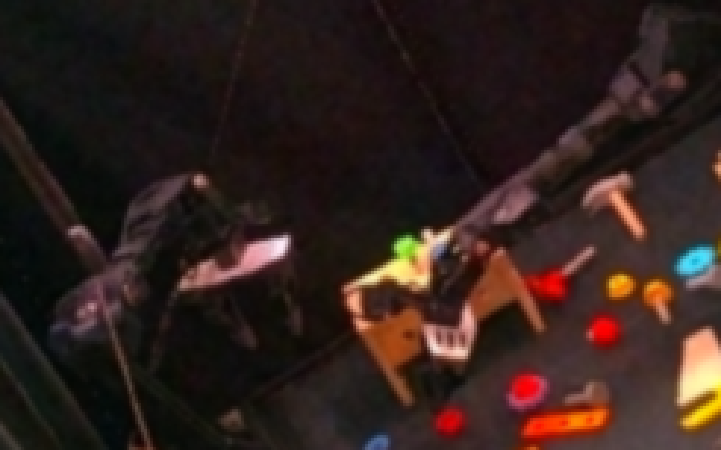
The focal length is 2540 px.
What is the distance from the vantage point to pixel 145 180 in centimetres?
326.5

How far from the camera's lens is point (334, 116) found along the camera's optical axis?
3.308 m

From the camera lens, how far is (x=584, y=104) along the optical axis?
3404mm

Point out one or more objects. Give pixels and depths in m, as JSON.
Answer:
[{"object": "hammer", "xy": [604, 192], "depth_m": 3.368}, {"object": "orange strip", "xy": [578, 422], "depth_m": 2.988}, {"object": "saw", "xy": [695, 366], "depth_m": 2.963}]

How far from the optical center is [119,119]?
10.586 feet

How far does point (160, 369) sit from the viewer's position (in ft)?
11.021

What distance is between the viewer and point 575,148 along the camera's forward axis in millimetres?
2945

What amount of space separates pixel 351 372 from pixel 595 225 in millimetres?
377

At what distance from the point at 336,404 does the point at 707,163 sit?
0.582 meters

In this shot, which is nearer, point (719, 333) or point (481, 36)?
point (719, 333)

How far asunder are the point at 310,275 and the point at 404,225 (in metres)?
0.142

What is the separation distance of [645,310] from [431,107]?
424 mm

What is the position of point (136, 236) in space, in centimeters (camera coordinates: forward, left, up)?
(291.4, 25.6, -1.3)

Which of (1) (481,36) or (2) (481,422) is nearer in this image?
(2) (481,422)

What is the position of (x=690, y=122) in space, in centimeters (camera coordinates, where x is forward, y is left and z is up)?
(343.1, -44.4, 13.9)

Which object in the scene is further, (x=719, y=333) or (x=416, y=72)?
(x=416, y=72)

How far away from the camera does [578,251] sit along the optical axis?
332.7 cm

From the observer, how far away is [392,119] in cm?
333.3
